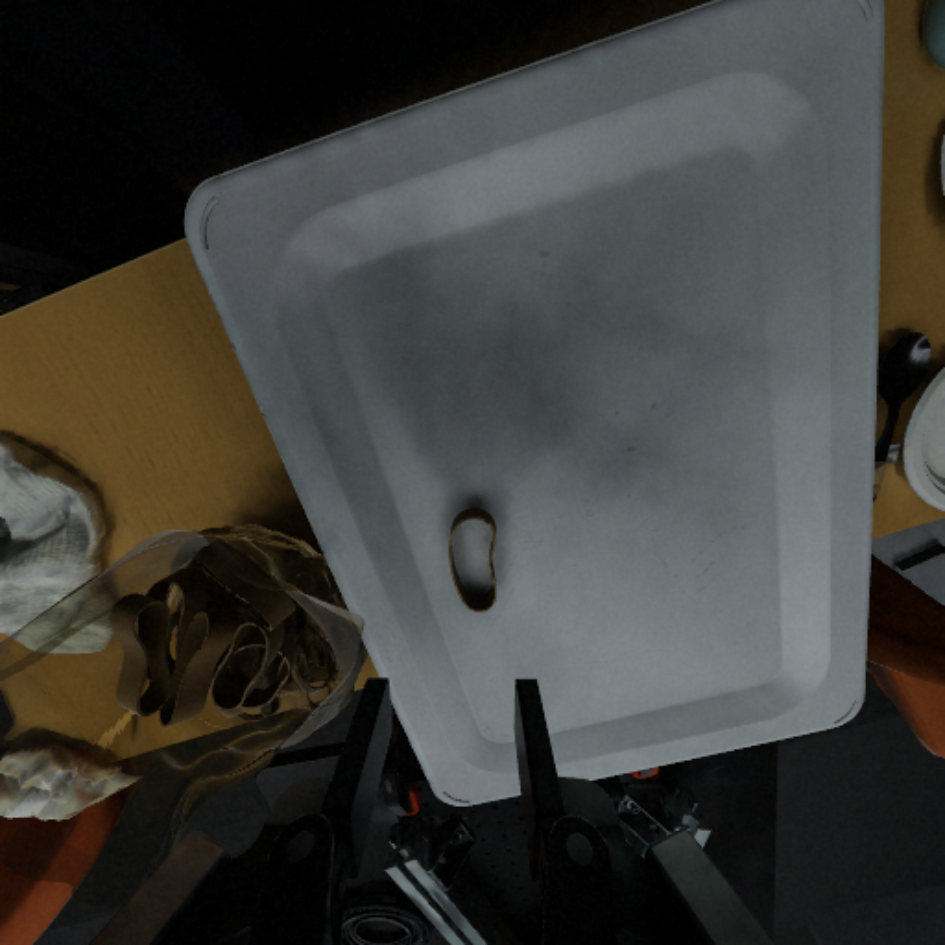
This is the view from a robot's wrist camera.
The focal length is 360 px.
Operator: Looking at the image, how far left or right of the fingertips is the rubber band near (x=189, y=685)? A rough figure will do.
Robot: left: 13 centimeters
Operator: If we only count the gripper's forward direction, how far is the rubber band near (x=189, y=685) from the fingertips? A rough figure will do.
Robot: around 4 centimeters
Operator: Would the gripper still be short of the spot at pixel (x=307, y=635) after advancing 20 centimeters in the direction it points? Answer yes or no.
Robot: no
Operator: what's the in-plane offset to the spot at pixel (x=632, y=563) from the tool tip's line
A rough figure will do.
Robot: right: 9 centimeters, then up: 1 centimeter
Operator: Find the distance between the spot at pixel (x=663, y=670) and the camera. A rough figure will do.
Robot: around 21 centimeters
